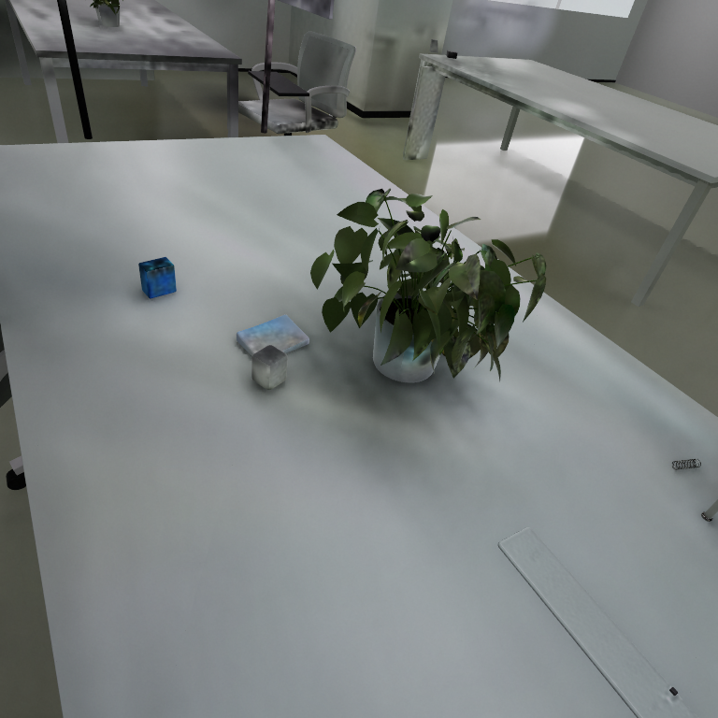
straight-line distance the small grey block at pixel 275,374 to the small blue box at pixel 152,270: 372 millimetres
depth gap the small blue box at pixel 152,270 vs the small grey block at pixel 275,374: 147 millimetres
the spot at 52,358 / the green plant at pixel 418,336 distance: 643 millimetres
